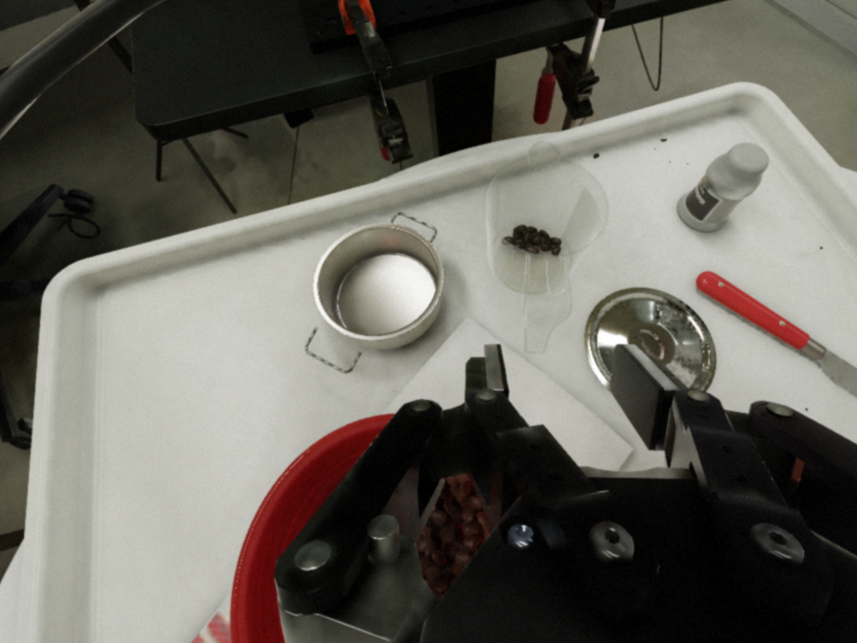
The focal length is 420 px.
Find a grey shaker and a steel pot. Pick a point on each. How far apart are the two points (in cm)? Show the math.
Grey shaker: at (729, 171), depth: about 31.3 cm
Steel pot: at (395, 306), depth: about 33.9 cm
Offset in the image plane: about 27.0 cm
Depth offset = 33.9 - 31.3 = 2.6 cm
Distance = sqrt(offset in the image plane^2 + depth offset^2) = sqrt(27.0^2 + 2.6^2) = 27.1 cm
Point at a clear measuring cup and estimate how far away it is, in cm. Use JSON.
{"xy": [543, 281], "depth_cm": 26.6}
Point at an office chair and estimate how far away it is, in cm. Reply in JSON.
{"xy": [10, 239], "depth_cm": 108.6}
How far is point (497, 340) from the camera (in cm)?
32.3
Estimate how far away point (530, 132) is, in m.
1.376
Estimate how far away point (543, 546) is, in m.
0.075
